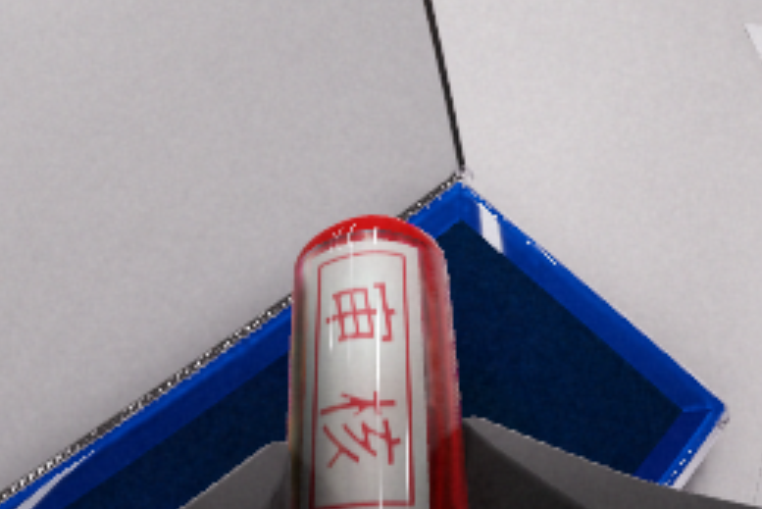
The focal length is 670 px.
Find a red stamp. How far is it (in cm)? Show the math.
Location: (348, 333)
Edge pixels: (288, 413), (461, 413)
Size in pixels = 461 - 288 = 173 px
True size ≈ 1.9 cm
Distance = focal length * true size / size in pixels = 670 * 1.9 / 173 = 7.4 cm
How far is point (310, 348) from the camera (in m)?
0.071
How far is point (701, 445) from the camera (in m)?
0.115
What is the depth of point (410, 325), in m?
0.069
